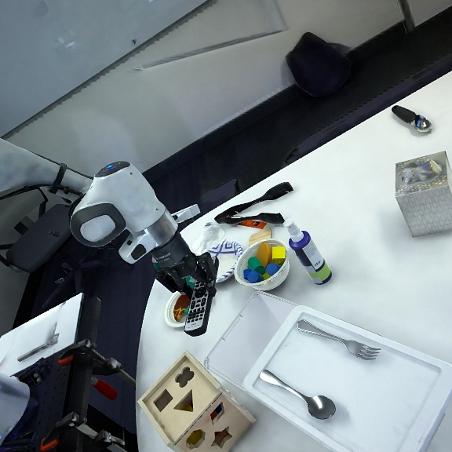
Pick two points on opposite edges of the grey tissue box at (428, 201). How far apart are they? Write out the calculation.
True size ≈ 17.0 cm
Edge pixels: (417, 157), (437, 233)
Apparent size = sqrt((437 - 417)^2 + (233 - 157)^2) = 79 px
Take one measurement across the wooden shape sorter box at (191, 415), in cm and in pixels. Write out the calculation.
True size ≈ 14.1 cm
Edge pixels: (165, 443), (222, 385)
Apparent size = sqrt((222 - 165)^2 + (443 - 385)^2) = 81 px
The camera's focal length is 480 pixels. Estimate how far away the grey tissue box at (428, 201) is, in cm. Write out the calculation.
Distance from the camera = focal length * true size / apparent size = 480 * 17.0 / 79 = 103.3 cm
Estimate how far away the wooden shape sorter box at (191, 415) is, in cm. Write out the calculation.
Distance from the camera = focal length * true size / apparent size = 480 * 14.1 / 81 = 83.6 cm
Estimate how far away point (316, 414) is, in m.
0.76
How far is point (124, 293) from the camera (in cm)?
291.4
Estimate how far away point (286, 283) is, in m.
1.19
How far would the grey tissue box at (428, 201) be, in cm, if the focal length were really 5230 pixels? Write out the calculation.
Distance from the camera = focal length * true size / apparent size = 5230 * 17.0 / 79 = 1125.4 cm
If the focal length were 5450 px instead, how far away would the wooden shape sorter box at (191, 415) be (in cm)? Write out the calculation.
Distance from the camera = focal length * true size / apparent size = 5450 * 14.1 / 81 = 948.7 cm
